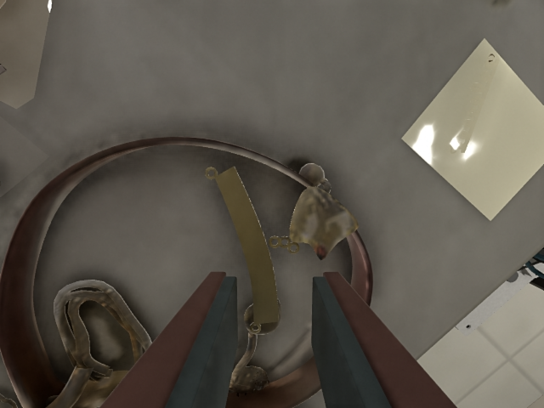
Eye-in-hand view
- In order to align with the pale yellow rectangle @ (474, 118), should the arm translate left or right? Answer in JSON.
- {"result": "right"}
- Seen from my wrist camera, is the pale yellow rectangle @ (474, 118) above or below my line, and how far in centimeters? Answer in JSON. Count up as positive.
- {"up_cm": 5.5}
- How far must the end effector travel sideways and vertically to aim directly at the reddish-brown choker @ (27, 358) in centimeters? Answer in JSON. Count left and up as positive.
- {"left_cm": 8.2, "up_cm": -2.5}
